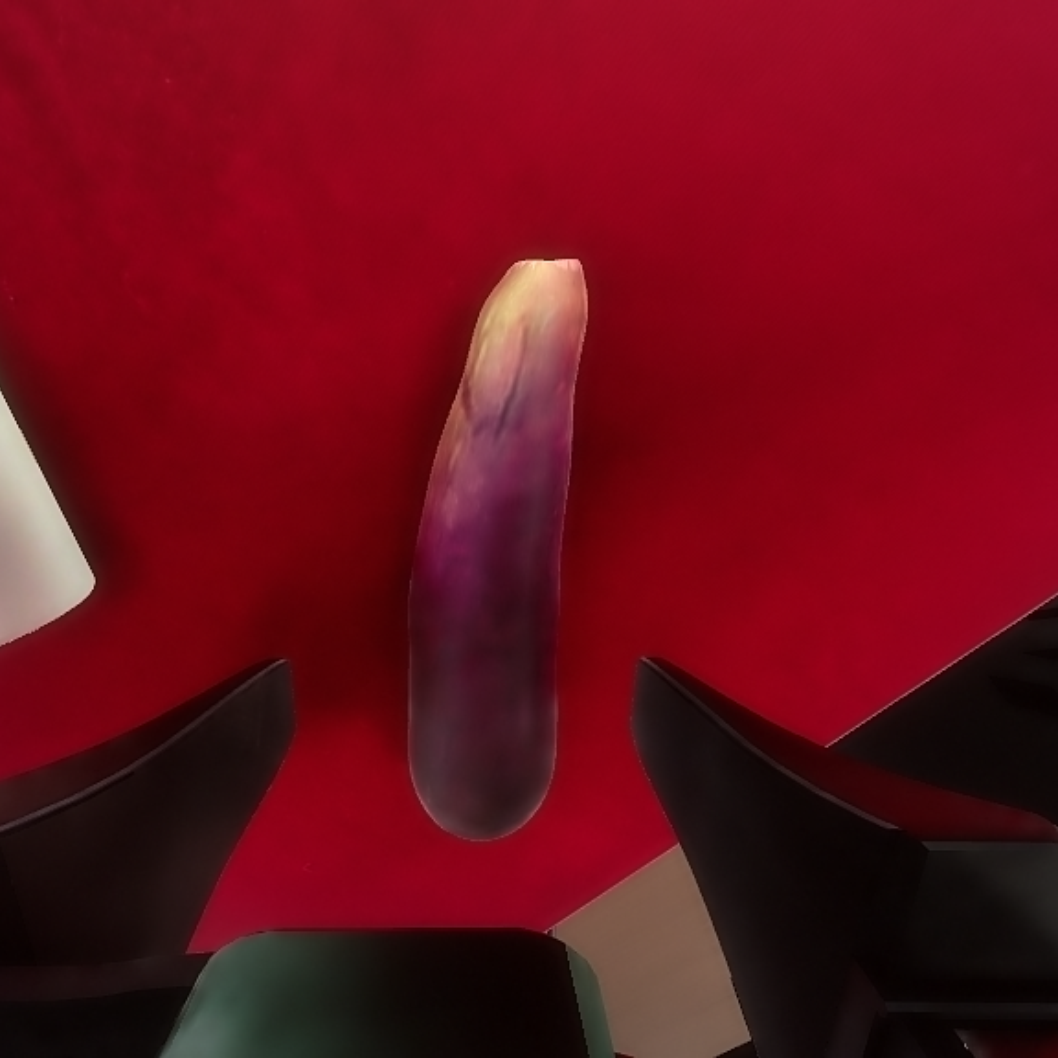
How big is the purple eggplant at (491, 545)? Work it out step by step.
True span ≈ 13.7 cm
Edges: (470, 841), (511, 266)
Span in the image = √((511 − 470)² + (841 − 266)²) = 576 px
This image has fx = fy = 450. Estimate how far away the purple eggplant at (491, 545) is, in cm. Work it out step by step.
Depth = focal length × true span ÷ span in the image = 450 × 13.7 ÷ 576 = 10.7 cm
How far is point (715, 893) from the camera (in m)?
0.079
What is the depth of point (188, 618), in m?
0.146
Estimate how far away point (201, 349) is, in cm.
11.6
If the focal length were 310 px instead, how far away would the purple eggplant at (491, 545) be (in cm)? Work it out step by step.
Depth = focal length × true span ÷ span in the image = 310 × 13.7 ÷ 576 = 7.4 cm
